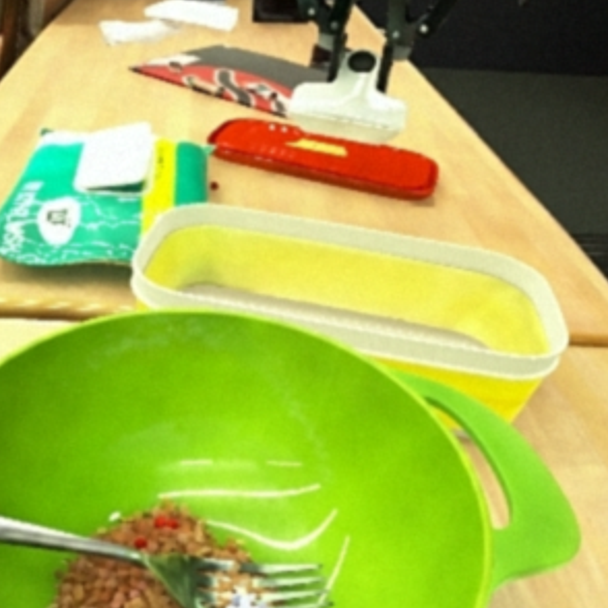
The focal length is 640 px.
**Question:** I'm checking: the green wipes package at x=87, y=205 further than 70 centimetres from the camera?
**Answer:** No

**Question:** The red food tub lid at x=389, y=168 and the spot at pixel x=476, y=207: distance, in cm?
**Answer:** 9.5 centimetres

**Question:** Please tell me the depth of the red food tub lid at x=389, y=168 as seen from the camera. I need it in cm.
**Answer:** 68.0 centimetres

**Question:** What's the camera depth reading for the green bowl at x=195, y=393, in cm?
**Answer:** 29.4 centimetres

**Question:** Is the spot at pixel x=207, y=226 nearer to the camera than the spot at pixel x=476, y=207, or the other way round?
**Answer:** The spot at pixel x=207, y=226

**Question:** closer to camera: the spot at pixel x=553, y=437 or the spot at pixel x=40, y=154?
**Answer:** The spot at pixel x=553, y=437

